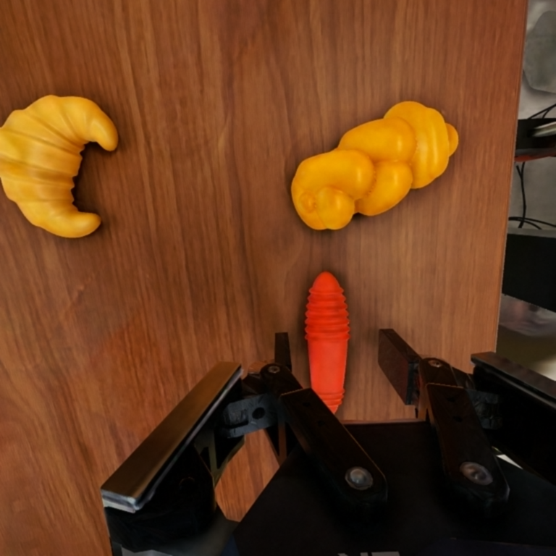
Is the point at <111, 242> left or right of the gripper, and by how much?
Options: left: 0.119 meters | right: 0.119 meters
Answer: left: 0.119 meters
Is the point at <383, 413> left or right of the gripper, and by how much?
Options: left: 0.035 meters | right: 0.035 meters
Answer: right: 0.035 meters
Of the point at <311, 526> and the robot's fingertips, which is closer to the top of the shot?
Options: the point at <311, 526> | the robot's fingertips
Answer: the robot's fingertips
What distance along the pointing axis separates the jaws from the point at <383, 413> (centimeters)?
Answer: 0.7 centimeters
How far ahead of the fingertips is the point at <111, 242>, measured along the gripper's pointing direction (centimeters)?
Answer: 0.7 centimeters
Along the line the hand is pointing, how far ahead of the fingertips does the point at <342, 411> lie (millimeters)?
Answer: 7 millimeters
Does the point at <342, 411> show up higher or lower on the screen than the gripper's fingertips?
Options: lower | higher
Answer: lower
